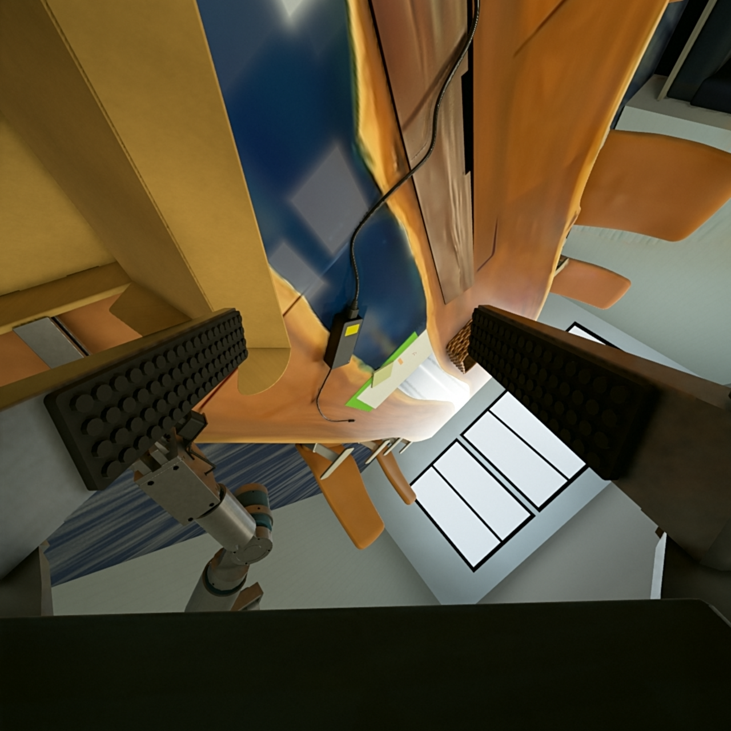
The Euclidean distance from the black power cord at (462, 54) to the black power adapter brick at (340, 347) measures 417 mm.
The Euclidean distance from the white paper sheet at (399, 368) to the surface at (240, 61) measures 764 mm.
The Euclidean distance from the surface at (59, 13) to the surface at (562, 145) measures 886 mm.
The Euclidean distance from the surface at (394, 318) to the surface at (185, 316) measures 508 mm.
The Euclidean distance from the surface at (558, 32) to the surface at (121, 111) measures 638 mm.
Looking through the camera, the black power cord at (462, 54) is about 305 mm away.
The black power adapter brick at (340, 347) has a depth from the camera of 540 mm.
